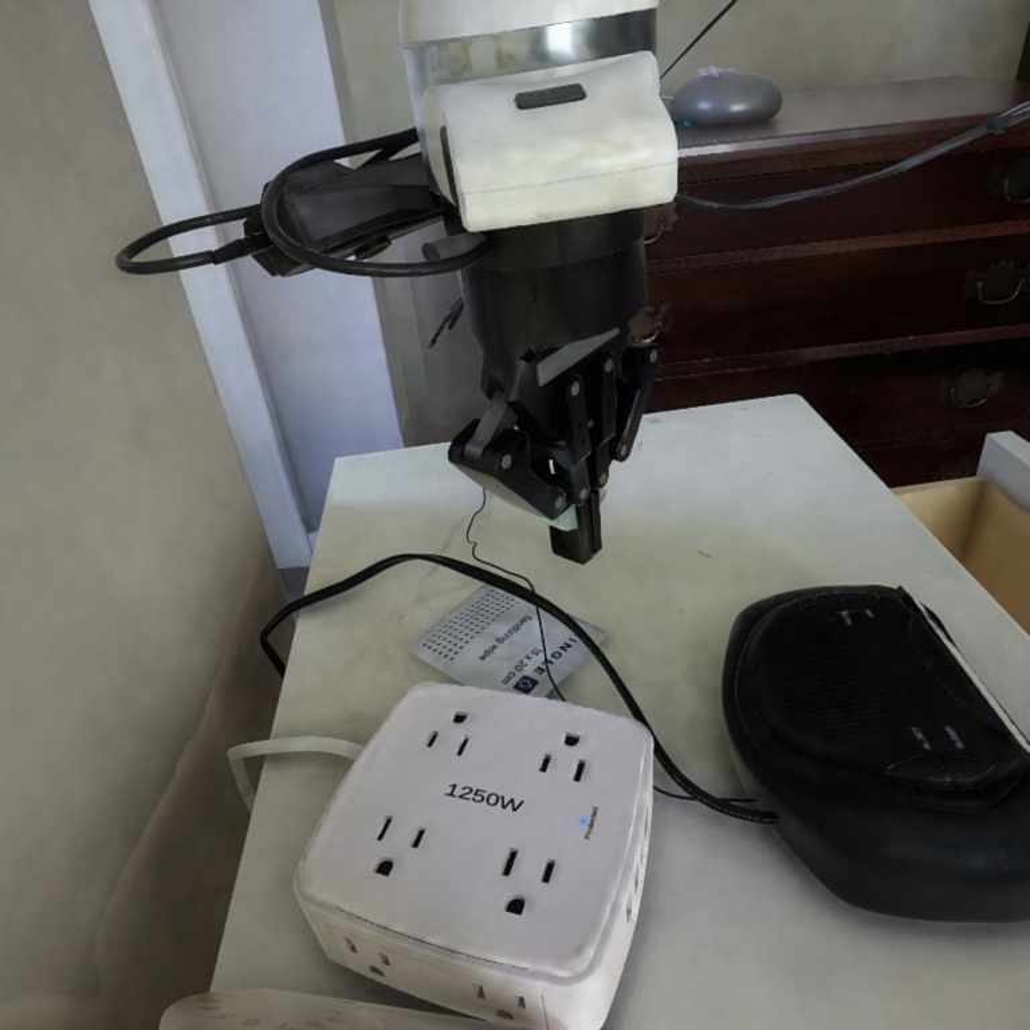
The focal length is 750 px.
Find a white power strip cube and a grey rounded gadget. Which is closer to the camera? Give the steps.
White power strip cube: at (445, 893), depth ≈ 23.0 cm
Grey rounded gadget: at (750, 103), depth ≈ 105.3 cm
Compare the depths: 23.0 < 105.3
Closer to the camera: white power strip cube
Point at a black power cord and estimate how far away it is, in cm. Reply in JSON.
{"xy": [480, 573], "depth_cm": 36.2}
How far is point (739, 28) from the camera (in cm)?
132.8
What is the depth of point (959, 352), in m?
1.172
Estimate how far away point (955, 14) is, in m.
1.343
